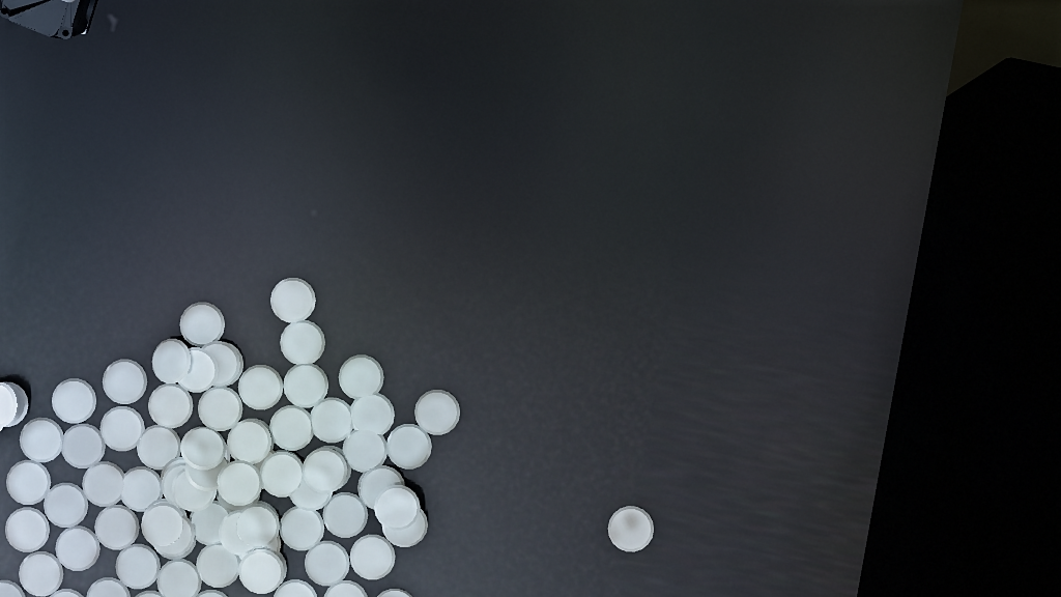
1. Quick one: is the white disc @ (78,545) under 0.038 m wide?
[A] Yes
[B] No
A
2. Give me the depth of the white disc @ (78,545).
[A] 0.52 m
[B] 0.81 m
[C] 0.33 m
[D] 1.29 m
D
